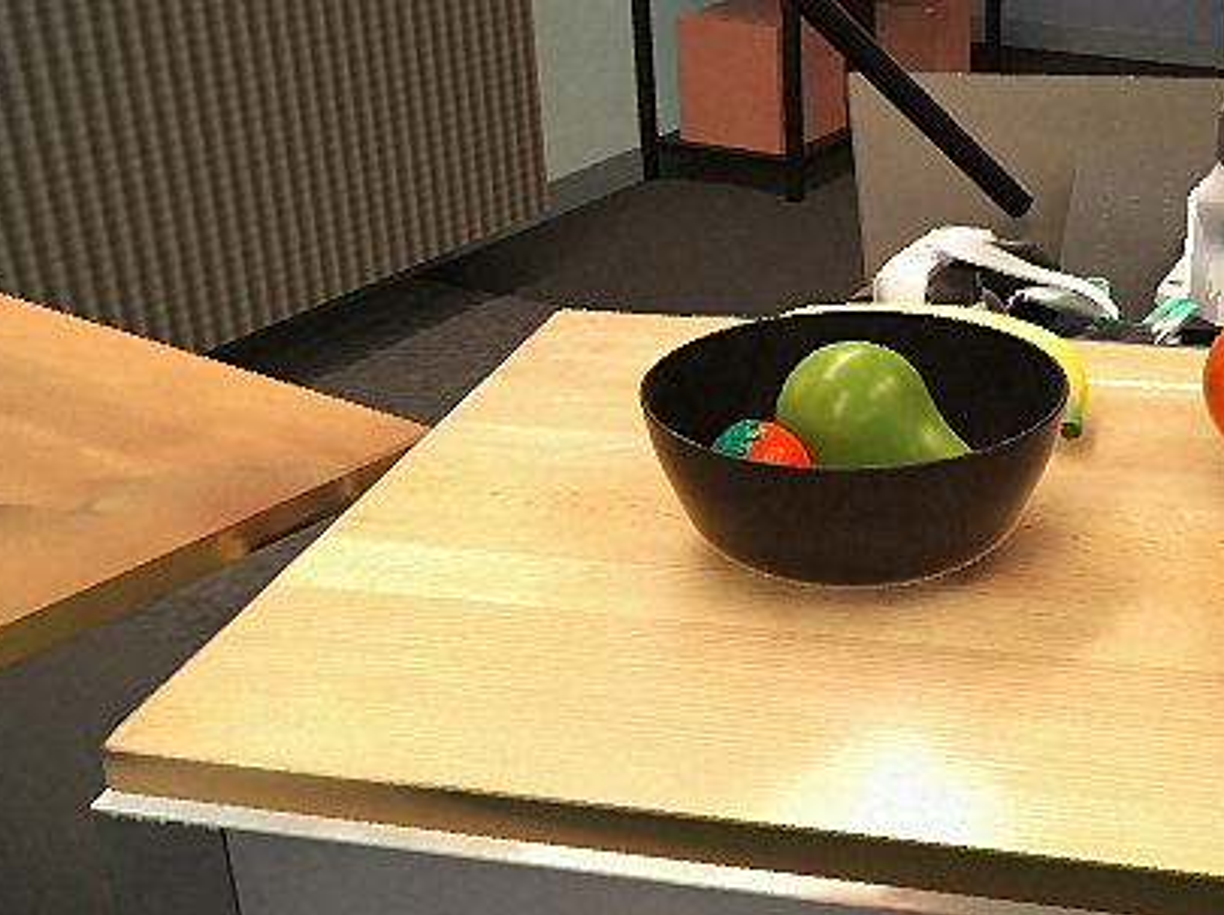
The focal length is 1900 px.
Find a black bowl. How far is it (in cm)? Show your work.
Pixel: (983, 487)
Opposite edges: (653, 449), (1054, 449)
Size in the image = 1054 - 653 = 401 px
Real size ~ 15.2 cm
Distance from the camera = focal length * real size / size in the image = 1900 * 15.2 / 401 = 72.0 cm
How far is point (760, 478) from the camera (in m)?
0.69
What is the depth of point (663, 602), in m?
0.73
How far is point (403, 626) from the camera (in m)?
0.72
